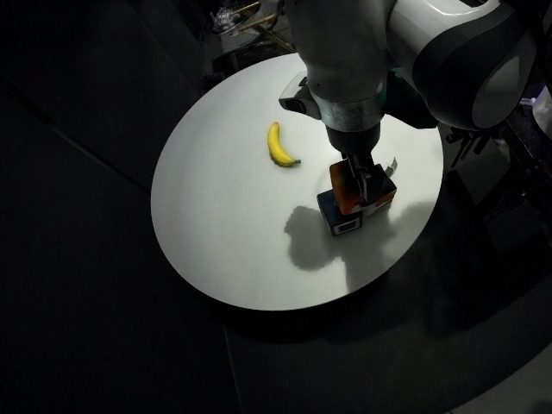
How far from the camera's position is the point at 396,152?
0.559m

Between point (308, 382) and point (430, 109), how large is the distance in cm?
128.7

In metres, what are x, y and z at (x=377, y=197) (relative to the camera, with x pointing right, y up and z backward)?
(0.148, 0.014, -0.325)

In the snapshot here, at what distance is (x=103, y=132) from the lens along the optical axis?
2.649 feet

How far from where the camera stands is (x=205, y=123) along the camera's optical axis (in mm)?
858

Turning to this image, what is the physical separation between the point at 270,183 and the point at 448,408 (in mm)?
1405

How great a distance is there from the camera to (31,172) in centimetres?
44.1

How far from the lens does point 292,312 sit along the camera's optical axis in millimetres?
1170

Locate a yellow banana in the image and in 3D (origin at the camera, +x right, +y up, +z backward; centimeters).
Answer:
[272, 137], at (-1.1, 19.9, -66.1)

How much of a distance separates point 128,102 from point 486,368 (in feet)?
7.781

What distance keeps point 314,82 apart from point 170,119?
1530mm

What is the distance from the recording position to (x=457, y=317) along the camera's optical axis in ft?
2.827

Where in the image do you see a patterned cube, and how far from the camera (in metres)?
(331, 210), 0.470 metres

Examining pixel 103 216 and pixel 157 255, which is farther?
pixel 157 255

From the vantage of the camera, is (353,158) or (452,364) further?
(452,364)

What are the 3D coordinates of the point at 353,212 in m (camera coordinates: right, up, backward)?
(0.149, -0.011, -0.442)

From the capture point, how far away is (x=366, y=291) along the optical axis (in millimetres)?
1093

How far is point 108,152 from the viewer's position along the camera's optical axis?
815 millimetres

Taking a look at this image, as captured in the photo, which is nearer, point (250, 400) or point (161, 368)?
point (161, 368)
